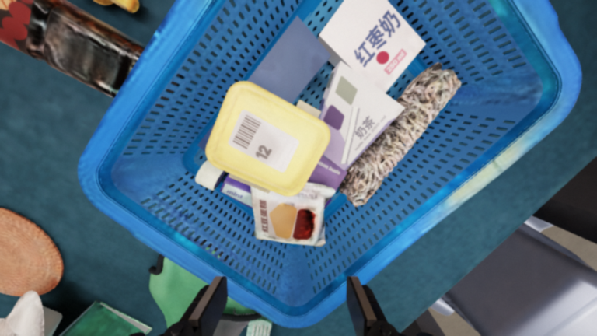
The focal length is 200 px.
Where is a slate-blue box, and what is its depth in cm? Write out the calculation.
Location: (299, 68)
Opposite edges: (272, 48), (313, 79)
Apparent size = sqrt((313 - 272)**2 + (79 - 48)**2) = 51 px
Real size ~ 4.9 cm
Distance = focal length * real size / apparent size = 200 * 4.9 / 51 = 19.2 cm
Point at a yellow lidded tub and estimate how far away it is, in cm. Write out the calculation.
Location: (251, 131)
Opposite edges: (216, 119), (319, 160)
Apparent size = sqrt((319 - 216)**2 + (160 - 119)**2) = 111 px
Real size ~ 8.6 cm
Distance = focal length * real size / apparent size = 200 * 8.6 / 111 = 15.5 cm
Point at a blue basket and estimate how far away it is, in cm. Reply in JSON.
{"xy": [112, 174], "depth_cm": 17.7}
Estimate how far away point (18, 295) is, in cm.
31.1
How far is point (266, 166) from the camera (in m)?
0.165
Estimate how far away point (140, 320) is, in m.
0.333
